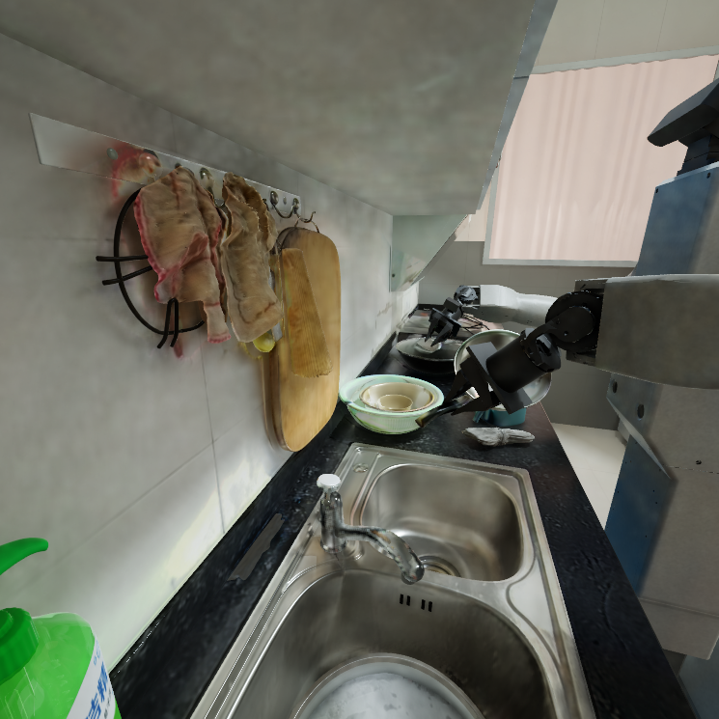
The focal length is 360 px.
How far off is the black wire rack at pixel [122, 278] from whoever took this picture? 30.1 cm
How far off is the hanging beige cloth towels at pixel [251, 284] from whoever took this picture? 42.2 cm
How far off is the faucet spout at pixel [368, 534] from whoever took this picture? 45.3 cm
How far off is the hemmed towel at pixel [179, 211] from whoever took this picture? 32.2 cm
